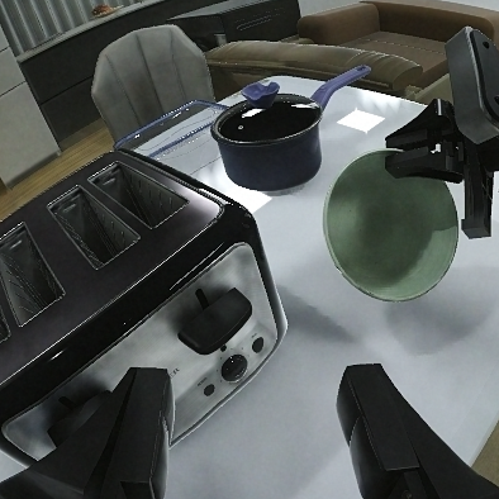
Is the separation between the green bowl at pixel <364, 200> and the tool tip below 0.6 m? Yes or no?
yes
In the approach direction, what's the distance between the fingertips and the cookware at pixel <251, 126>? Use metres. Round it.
approx. 0.43 m
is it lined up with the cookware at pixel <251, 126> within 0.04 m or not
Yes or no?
no
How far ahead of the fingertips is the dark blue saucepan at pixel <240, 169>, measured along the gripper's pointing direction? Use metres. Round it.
approx. 0.44 m
